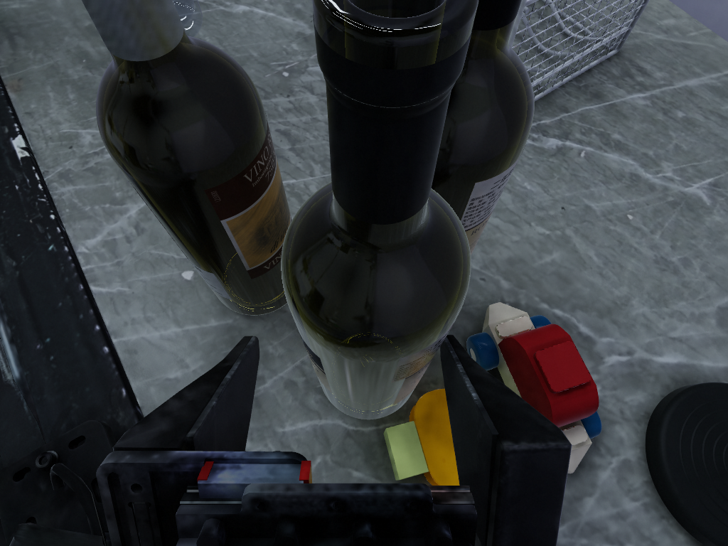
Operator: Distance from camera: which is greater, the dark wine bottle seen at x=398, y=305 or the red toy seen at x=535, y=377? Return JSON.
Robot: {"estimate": "red toy"}
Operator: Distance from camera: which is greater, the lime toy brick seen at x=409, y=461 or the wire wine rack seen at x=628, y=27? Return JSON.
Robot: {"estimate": "wire wine rack"}
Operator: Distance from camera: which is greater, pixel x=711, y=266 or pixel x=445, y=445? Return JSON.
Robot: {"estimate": "pixel x=711, y=266"}
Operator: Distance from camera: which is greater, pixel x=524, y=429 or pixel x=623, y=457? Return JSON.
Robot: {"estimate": "pixel x=623, y=457"}
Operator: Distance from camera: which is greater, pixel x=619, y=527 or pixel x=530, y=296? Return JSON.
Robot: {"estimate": "pixel x=530, y=296"}
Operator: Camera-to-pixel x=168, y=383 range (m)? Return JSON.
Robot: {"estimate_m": 0.338}
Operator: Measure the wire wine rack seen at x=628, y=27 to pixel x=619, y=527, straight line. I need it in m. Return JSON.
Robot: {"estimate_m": 0.471}
